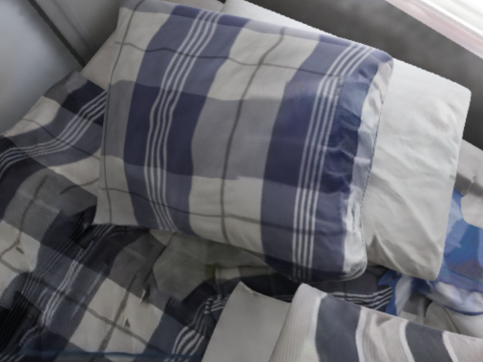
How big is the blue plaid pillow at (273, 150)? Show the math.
True size ~ 54.2 cm
Edges: (104, 117), (371, 170)
Size in pixels = sqrt((371 - 104)**2 + (170 - 117)**2) = 272 px
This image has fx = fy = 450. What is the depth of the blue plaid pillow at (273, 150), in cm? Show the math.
Distance = focal length * true size / size in pixels = 450 * 54.2 / 272 = 89.7 cm
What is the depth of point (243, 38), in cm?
82.5
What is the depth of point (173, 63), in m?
0.839
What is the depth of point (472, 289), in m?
1.036
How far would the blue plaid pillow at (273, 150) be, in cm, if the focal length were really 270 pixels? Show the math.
Distance = focal length * true size / size in pixels = 270 * 54.2 / 272 = 53.8 cm
